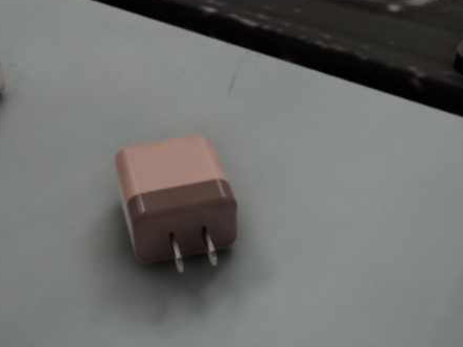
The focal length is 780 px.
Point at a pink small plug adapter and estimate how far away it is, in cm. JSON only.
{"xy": [170, 203], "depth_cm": 29.4}
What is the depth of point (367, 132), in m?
0.359
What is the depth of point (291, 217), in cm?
32.2
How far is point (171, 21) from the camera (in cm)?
46.6
